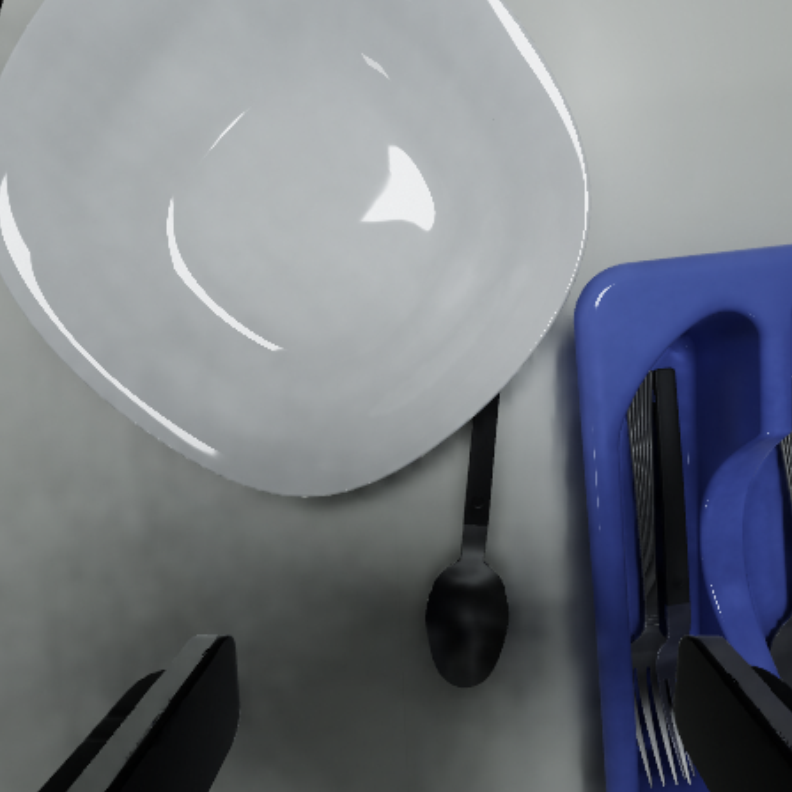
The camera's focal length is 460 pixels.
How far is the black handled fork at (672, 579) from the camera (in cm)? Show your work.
Physical size: about 18.7 cm
Opposite edges: (671, 367), (674, 749)
Apparent size = sqrt((674 - 671)^2 + (749 - 367)^2) = 382 px
Depth = focal length * physical size / apparent size = 460 * 18.7 / 382 = 22.5 cm
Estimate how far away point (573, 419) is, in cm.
22.2
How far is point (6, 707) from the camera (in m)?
0.243
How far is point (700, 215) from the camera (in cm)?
20.9
